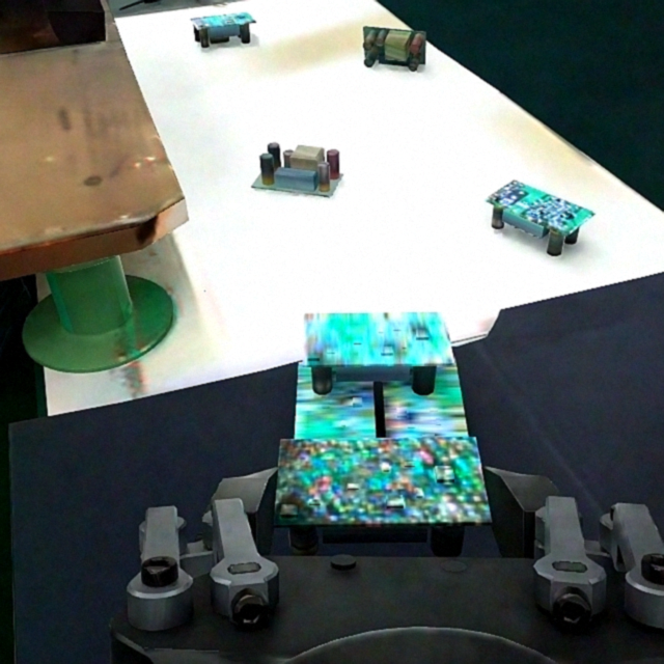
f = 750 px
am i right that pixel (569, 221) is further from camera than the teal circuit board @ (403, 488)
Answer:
yes
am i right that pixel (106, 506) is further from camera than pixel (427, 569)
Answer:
yes
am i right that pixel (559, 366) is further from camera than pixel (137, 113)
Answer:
no
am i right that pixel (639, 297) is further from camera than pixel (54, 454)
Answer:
yes
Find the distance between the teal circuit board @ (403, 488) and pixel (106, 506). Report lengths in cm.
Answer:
about 14.8 centimetres
